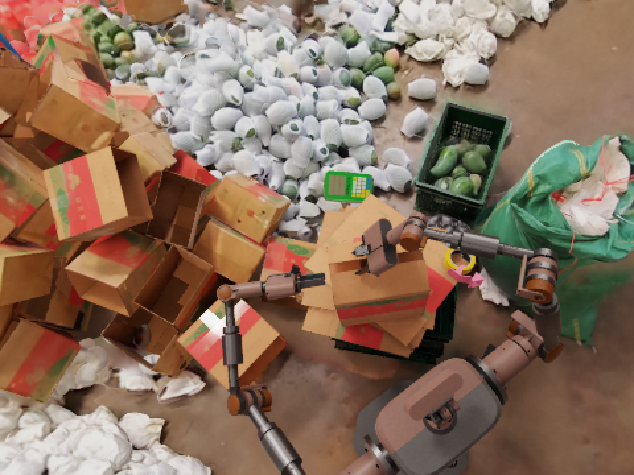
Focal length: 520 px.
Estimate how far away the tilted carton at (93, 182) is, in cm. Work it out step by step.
Actual size ~ 33.6 cm
Edge pixels: (86, 154), (107, 234)
Size in the image = sqrt((107 - 86)**2 + (234 - 154)**2) = 83 px
Distance from the camera = focal length * actual size / size in the image = 520 * 33.6 / 83 = 210.5 cm
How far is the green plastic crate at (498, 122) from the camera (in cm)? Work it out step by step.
Actual size ~ 35.3 cm
Edge pixels: (426, 153), (493, 174)
Size in the image = sqrt((493 - 426)**2 + (174 - 153)**2) = 70 px
Distance from the camera = focal length * actual size / size in the image = 520 * 35.3 / 70 = 262.2 cm
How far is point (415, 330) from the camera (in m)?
1.866
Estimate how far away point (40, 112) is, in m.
2.218
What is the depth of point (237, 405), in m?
1.508
